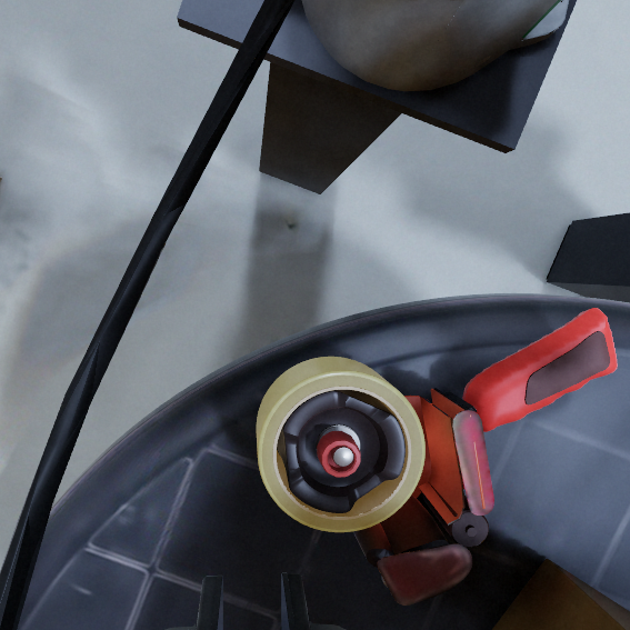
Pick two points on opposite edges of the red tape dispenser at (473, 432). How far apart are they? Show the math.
Actual span ≈ 17.4 cm
Edge pixels: (377, 567), (543, 336)
Span in the image = √((543 - 377)² + (567 - 336)²) = 284 px
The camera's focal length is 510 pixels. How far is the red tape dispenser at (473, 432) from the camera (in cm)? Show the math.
Distance from the camera = focal length × actual span / span in the image = 510 × 17.4 / 284 = 31.2 cm
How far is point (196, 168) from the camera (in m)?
0.106
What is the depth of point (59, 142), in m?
1.006
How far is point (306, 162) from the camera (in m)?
0.786
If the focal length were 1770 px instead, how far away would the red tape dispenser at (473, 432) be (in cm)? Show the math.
Distance from the camera = focal length × actual span / span in the image = 1770 × 17.4 / 284 = 108.4 cm
